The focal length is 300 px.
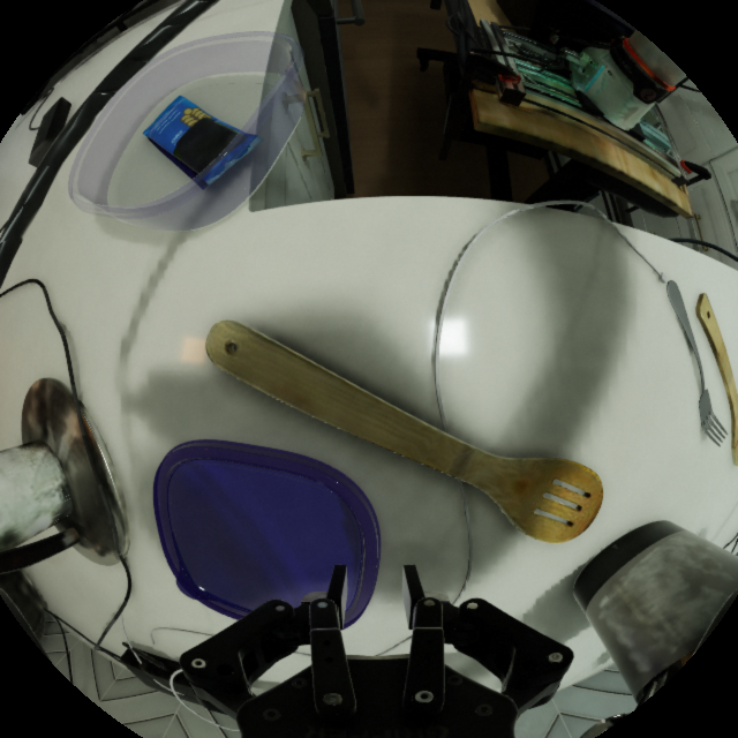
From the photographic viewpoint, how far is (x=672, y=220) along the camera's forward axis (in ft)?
2.15

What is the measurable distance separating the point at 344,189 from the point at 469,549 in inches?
44.79

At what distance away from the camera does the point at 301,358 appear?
154mm

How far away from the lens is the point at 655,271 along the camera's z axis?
0.16m

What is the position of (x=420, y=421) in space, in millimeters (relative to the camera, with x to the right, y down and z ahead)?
(28, 28, 158)

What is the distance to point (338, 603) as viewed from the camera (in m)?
0.11

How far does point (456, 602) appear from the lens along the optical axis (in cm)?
17.5

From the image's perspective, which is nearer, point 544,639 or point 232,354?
point 544,639

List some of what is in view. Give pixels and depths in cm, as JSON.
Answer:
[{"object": "purple plastic container", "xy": [104, 173], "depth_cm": 14.2}, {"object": "white cable", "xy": [662, 278], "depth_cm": 15.4}, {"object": "metal fork", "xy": [676, 303], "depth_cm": 15.8}]

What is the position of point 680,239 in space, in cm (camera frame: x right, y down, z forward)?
(59.5, -24.7, 30.2)

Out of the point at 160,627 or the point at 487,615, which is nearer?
the point at 487,615

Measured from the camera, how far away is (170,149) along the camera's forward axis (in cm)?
14.6

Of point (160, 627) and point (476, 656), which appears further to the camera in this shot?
point (160, 627)

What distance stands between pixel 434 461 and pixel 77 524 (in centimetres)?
33.5

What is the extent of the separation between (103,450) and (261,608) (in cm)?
18.8

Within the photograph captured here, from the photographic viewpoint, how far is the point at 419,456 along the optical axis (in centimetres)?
15.8

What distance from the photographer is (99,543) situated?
16.5 cm

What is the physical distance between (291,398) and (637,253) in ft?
0.92
